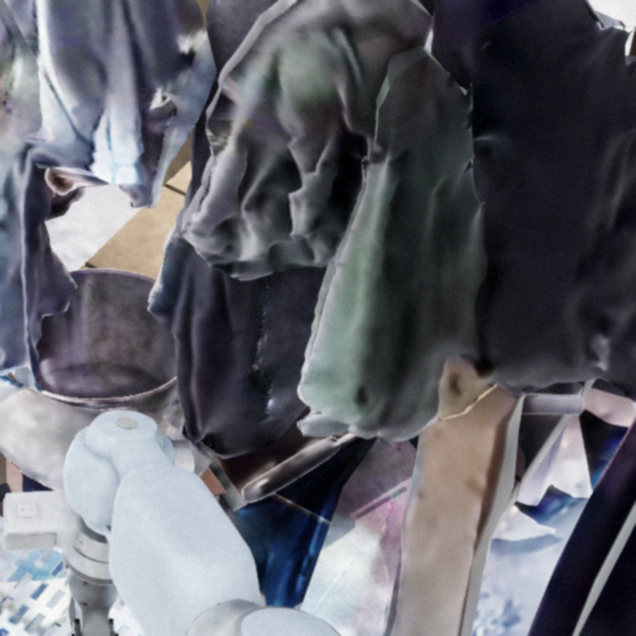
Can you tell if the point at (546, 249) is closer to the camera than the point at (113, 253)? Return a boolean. true
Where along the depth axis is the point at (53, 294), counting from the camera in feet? 5.5
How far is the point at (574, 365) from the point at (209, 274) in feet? 1.0
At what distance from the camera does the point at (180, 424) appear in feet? 6.7
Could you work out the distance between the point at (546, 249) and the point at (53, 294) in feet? 1.7
